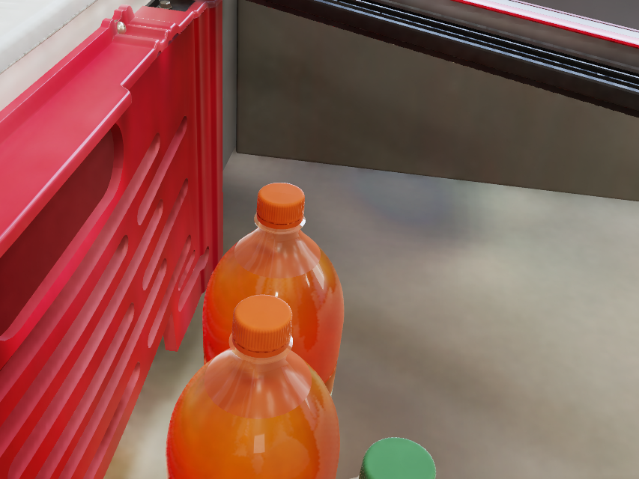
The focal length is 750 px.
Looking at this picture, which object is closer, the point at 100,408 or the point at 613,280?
the point at 100,408

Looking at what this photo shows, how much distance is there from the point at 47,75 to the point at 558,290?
746 mm

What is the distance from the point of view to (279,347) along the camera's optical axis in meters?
0.369

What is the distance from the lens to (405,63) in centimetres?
112.7

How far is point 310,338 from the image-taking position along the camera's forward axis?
1.579ft

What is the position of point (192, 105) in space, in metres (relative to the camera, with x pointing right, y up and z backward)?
(-0.106, 0.112, -0.631)

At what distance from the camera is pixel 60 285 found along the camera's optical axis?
1.347 ft

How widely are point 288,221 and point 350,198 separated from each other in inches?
27.44

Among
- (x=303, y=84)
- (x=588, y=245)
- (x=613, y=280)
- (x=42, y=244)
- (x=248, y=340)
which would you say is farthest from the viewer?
(x=303, y=84)

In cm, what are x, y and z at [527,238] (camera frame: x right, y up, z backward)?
(30.1, 0.2, -109.3)

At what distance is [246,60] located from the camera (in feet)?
3.795

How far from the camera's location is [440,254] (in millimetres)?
1044

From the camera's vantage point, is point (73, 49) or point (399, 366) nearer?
point (73, 49)

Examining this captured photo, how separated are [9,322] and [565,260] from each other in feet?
2.771

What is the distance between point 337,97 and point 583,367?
21.61 inches

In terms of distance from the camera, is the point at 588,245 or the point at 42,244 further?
the point at 588,245

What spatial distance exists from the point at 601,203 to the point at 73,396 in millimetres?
961

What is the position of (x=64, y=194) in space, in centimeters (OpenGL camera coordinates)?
(-14.1, 2.5, -41.6)

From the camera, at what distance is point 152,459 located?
72.4 centimetres

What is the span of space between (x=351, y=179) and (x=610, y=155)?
0.401m

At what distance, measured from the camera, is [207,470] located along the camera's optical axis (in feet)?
1.241

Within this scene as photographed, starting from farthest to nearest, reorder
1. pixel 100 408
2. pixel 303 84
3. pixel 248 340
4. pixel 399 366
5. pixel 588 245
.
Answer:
pixel 303 84 > pixel 588 245 > pixel 399 366 > pixel 100 408 > pixel 248 340

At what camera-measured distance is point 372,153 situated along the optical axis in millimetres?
1215
